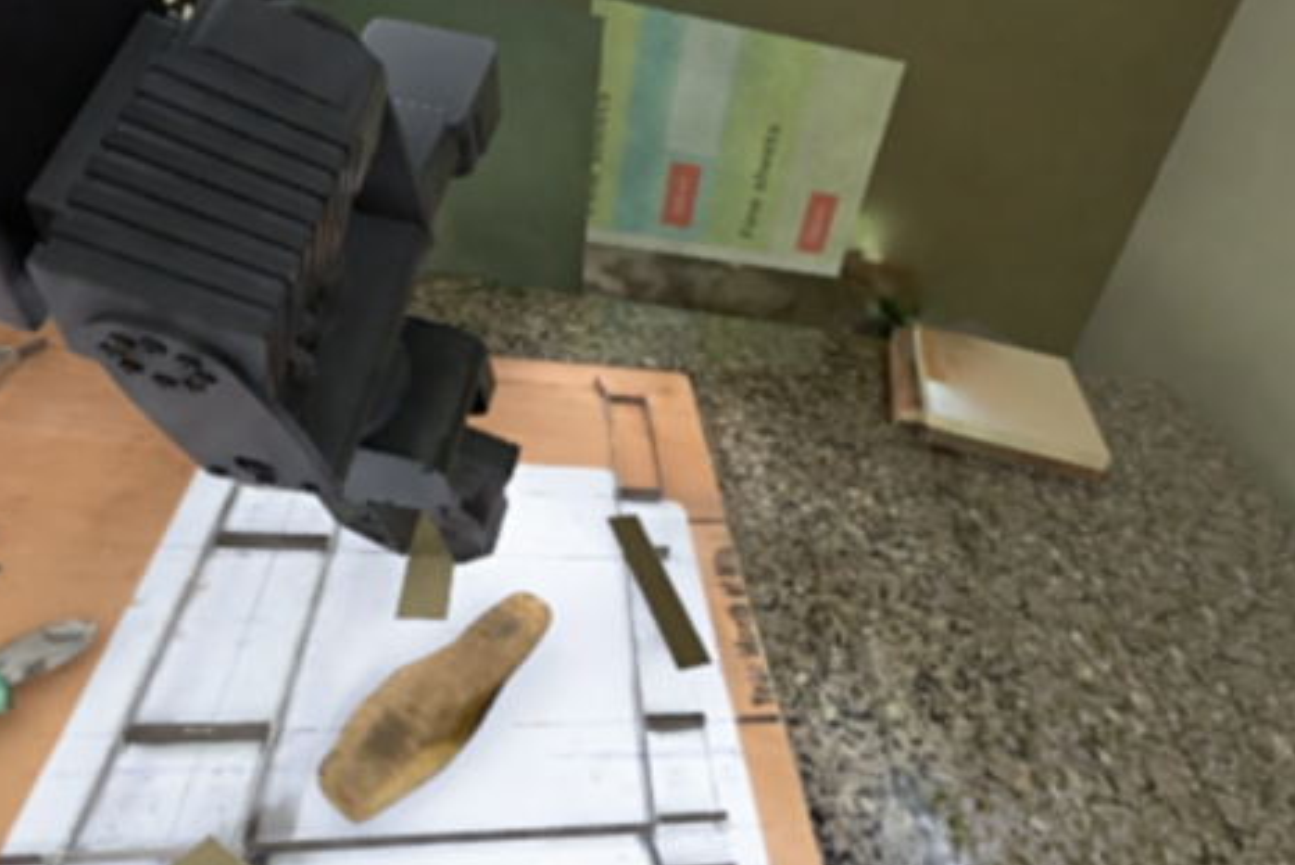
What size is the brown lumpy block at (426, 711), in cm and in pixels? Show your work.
True size ~ 14.5 cm
Endpoints: (332, 806), (540, 598)
Size in the image = sqrt((540 - 332)**2 + (806 - 598)**2) = 294 px
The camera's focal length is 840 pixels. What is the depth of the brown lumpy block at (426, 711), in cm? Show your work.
Distance = focal length * true size / size in the image = 840 * 14.5 / 294 = 41.4 cm
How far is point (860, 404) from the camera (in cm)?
84.4
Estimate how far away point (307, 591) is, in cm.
49.3
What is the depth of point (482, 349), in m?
0.304
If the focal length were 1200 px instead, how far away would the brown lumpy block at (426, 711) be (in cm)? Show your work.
Distance = focal length * true size / size in the image = 1200 * 14.5 / 294 = 59.2 cm
